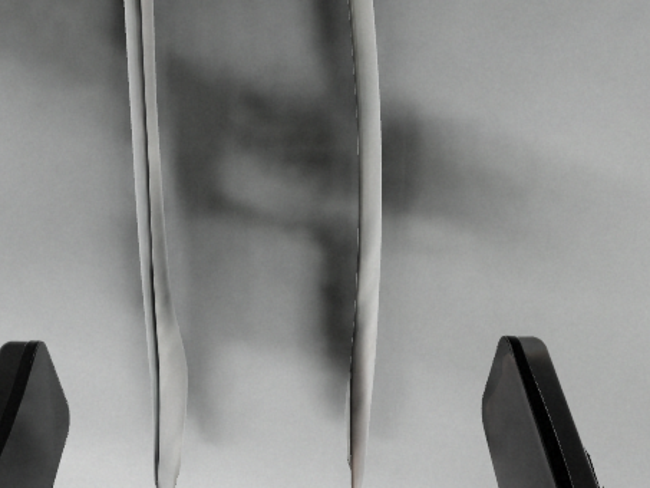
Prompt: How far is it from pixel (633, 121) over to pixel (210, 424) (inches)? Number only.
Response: 6.0

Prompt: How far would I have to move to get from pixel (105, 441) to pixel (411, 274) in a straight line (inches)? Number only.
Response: 4.7

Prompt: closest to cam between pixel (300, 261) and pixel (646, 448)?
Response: pixel (300, 261)

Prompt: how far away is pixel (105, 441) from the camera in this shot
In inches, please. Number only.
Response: 9.4

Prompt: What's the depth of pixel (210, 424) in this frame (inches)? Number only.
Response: 9.2

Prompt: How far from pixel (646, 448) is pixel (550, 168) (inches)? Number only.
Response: 5.0

